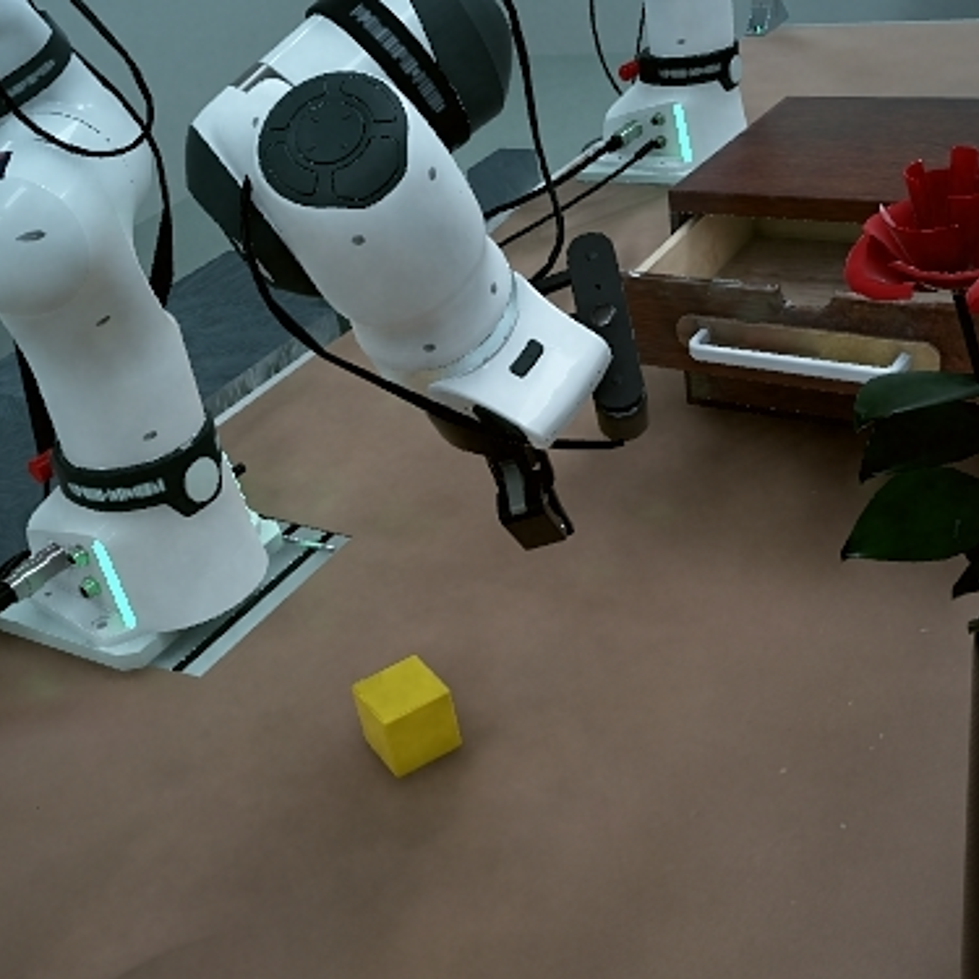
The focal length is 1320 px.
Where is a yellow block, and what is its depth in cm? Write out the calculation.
Pixel: (419, 716)
Endpoints: (383, 668), (430, 762)
Span in the image = √((430 − 383)² + (762 − 668)²) = 105 px
Actual span ≈ 6.9 cm
Distance from the camera = focal length × actual span ÷ span in the image = 1320 × 6.9 ÷ 105 = 86.7 cm
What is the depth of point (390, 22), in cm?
64.5
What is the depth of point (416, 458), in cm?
123.9
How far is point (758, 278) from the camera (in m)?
1.166
